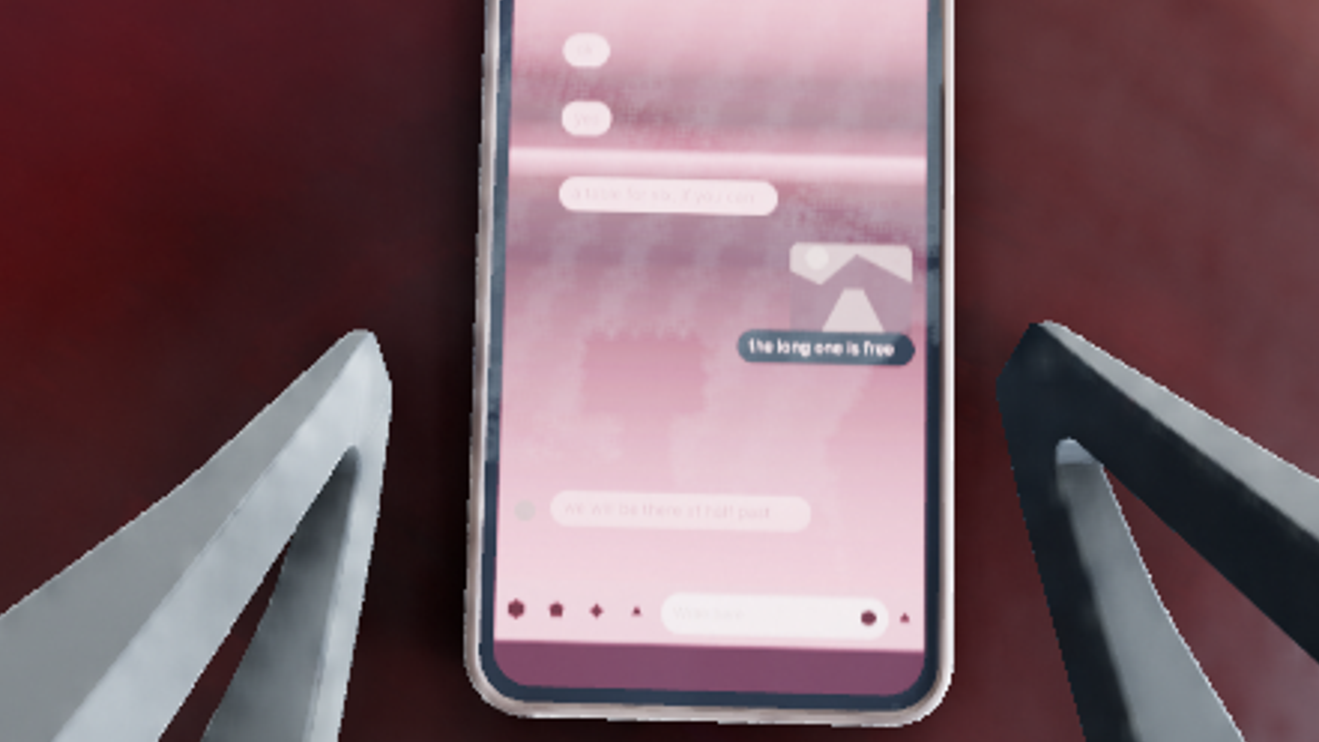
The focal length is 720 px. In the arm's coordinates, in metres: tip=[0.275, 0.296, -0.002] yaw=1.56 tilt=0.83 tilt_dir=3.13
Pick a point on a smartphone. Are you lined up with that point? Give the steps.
Smartphone: pixel (797, 306)
Where the gripper would land, going straight down: (683, 353)
Error right in the picture ≈ 0.018 m
Error up in the picture ≈ 0.007 m
Picture right, in the arm's axes = (cos(yaw), sin(yaw)) = (cos(1.56), sin(1.56)) = (0.011, 1.000)
Picture up, in the arm's axes = (-sin(yaw), cos(yaw)) = (-1.000, 0.011)
Move = error right · picture right + error up · picture up = 0.018 · (0.011, 1.000) + 0.007 · (-1.000, 0.011) = (-0.007, 0.018) m
Goal = tip + move = (0.275, 0.296) + (-0.007, 0.018) = (0.268, 0.314) m
Length of the move = √((-0.007)² + 0.018²) = 0.019 m
Lined up (within 0.02 m)? 0.019 < 0.02, so yes
